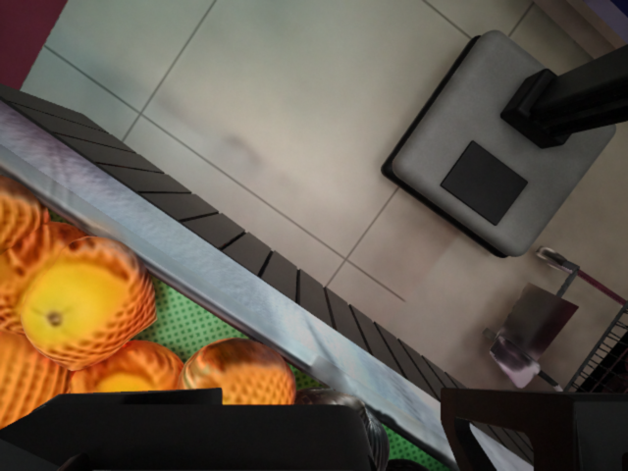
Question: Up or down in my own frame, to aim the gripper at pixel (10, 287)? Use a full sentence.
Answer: In the gripper's frame, the vertical direction toward pixel (10, 287) is up.

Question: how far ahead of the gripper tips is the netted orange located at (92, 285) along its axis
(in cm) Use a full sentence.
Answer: In the pointing direction, the distance still to close between the jaws and the netted orange located at (92, 285) is 10.8cm.

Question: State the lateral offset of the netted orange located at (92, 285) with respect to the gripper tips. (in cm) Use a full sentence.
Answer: Compared with the fingertips, the netted orange located at (92, 285) sits off to the side by 16.3cm left.

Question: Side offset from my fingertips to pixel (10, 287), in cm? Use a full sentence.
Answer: Measured sideways from the fingers, the position of pixel (10, 287) is 21.5cm left.

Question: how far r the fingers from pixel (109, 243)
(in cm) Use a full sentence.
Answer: The straight-line distance between the gripper tips and pixel (109, 243) is 21.6cm.

